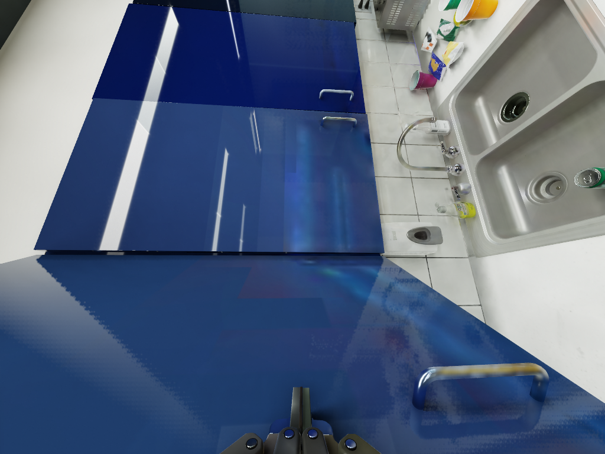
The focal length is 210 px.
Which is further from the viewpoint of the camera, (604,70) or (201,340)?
(604,70)

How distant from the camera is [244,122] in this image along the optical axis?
0.624 meters

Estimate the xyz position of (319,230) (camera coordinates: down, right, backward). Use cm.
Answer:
(1.0, 4.5, -53.8)

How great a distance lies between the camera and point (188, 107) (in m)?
0.626

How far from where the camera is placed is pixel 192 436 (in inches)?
5.31

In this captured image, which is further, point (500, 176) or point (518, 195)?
point (500, 176)

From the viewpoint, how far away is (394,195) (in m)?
1.009

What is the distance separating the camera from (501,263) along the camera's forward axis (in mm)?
796

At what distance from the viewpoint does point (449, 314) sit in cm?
28.1

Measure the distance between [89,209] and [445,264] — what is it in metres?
1.248

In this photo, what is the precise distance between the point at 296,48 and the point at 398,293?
2.845ft

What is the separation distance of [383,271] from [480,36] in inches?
47.07

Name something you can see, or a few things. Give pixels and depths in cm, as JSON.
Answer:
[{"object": "purple cup", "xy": [422, 80], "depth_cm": 114.0}, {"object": "grey wall fixture", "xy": [431, 234], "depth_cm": 83.4}, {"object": "yellow snack bag", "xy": [448, 54], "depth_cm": 100.0}, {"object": "green snack bag", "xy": [450, 31], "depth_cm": 102.0}, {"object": "closed blue cupboard door", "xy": [154, 152], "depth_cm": 57.1}]

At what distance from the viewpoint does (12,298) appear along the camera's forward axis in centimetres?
29.3

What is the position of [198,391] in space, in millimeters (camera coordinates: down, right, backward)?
(131, -83, -166)

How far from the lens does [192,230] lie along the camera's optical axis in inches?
20.23

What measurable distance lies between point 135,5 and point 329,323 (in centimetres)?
122.1

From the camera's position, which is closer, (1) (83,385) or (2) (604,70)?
(1) (83,385)
